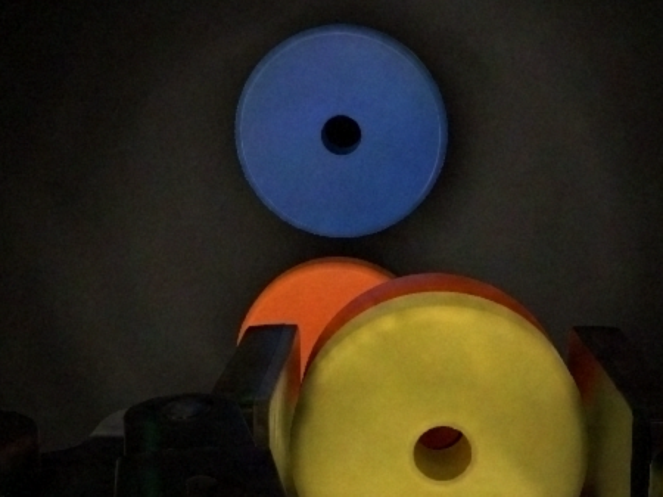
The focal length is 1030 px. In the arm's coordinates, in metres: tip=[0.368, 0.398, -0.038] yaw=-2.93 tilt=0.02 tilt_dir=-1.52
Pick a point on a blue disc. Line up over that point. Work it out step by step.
Blue disc: pixel (408, 133)
Spot straight below the gripper: (421, 323)
Offset right in the picture: about -0.002 m
Offset up in the picture: about 0.034 m
Picture right, in the arm's axes = (cos(yaw), sin(yaw)) = (cos(-2.93), sin(-2.93)) = (-0.978, -0.210)
Picture up, in the arm's axes = (-sin(yaw), cos(yaw)) = (0.210, -0.978)
Move = offset right * picture right + offset up * picture up = -0.002 * (-0.978, -0.210) + 0.034 * (0.210, -0.978) = (0.009, -0.033) m
Goal = tip + move = (0.368, 0.398) + (0.009, -0.033) = (0.377, 0.365) m
Length of the move = sqrt(0.009^2 + (-0.033)^2) = 0.034 m
Lined up before the move (within 0.02 m)? 0.034 >= 0.02, so no
